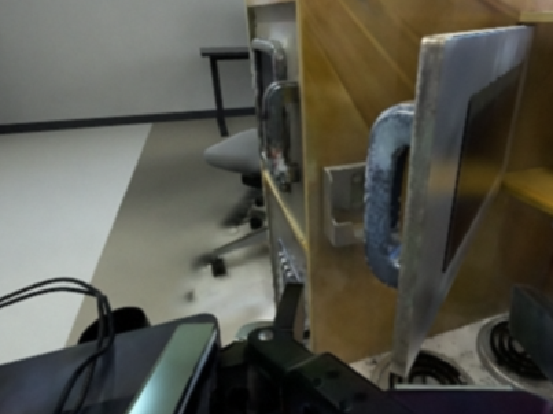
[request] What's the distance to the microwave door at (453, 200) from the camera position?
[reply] Approx. 19.0 cm
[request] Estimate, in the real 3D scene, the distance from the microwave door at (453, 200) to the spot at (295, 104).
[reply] Approx. 22.2 cm
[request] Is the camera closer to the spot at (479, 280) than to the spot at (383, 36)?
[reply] No
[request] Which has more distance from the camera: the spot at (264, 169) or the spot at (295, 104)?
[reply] The spot at (264, 169)
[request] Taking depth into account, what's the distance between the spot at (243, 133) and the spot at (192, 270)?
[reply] Approx. 63.2 cm
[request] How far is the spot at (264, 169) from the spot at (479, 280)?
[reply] Approx. 37.8 cm
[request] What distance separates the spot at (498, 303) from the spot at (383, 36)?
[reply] Approx. 43.5 cm
